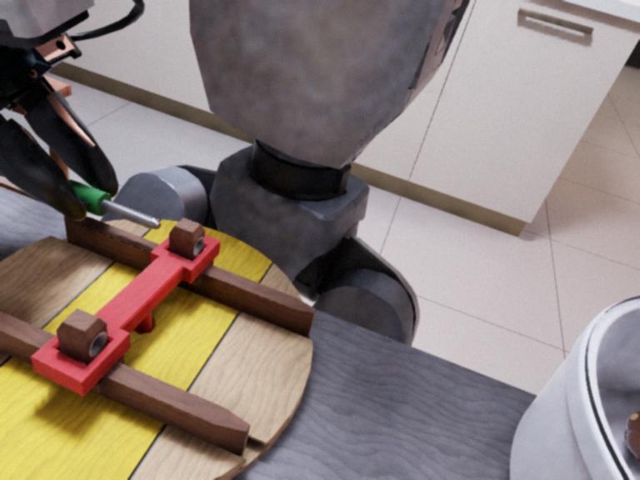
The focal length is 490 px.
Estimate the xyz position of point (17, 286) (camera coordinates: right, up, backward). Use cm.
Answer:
(-17.6, -2.7, -28.6)

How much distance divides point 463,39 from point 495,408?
4.687 feet

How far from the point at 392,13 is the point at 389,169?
1.536m

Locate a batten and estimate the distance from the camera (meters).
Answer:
(287, 315), 0.297 meters

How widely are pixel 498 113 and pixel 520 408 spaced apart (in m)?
1.447

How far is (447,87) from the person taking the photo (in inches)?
62.43

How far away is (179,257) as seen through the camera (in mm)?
291

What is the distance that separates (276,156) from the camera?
413 millimetres

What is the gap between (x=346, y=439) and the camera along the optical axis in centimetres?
26.6

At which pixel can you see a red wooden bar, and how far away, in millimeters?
[129,306], 255 millimeters

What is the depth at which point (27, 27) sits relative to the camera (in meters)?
0.210

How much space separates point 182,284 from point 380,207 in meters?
1.550

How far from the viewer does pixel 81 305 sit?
11.22 inches

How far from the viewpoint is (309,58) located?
327mm

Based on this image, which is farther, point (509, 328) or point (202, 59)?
point (509, 328)

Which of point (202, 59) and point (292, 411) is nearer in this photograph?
point (292, 411)

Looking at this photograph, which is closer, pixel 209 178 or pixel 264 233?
pixel 264 233

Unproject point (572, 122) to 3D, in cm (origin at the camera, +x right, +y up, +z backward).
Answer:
(78.6, 36.5, -152.9)

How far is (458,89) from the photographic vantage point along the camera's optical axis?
5.180ft
